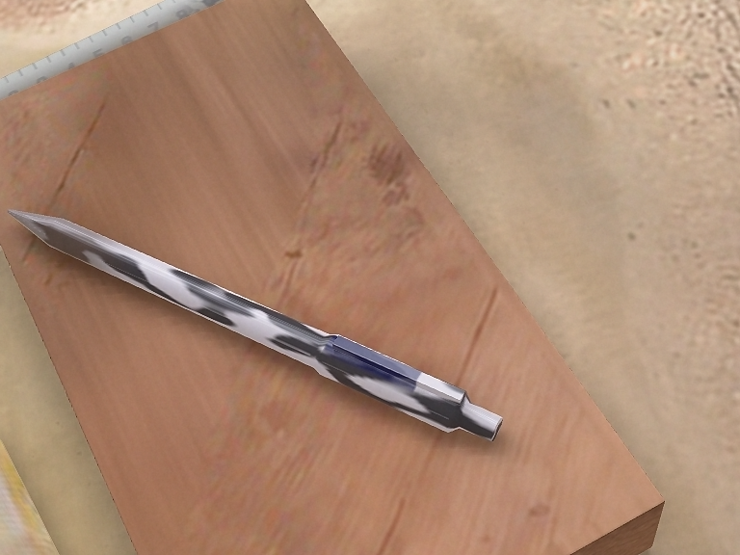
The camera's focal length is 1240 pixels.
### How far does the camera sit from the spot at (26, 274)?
Approx. 320 mm

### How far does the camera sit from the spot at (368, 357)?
Approx. 285 mm

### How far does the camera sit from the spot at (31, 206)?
Approx. 331 mm

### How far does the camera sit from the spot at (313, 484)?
Approx. 281 mm

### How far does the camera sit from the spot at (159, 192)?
Approx. 330 mm

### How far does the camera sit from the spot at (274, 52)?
Approx. 353 mm

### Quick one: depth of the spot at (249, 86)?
Approx. 347 mm

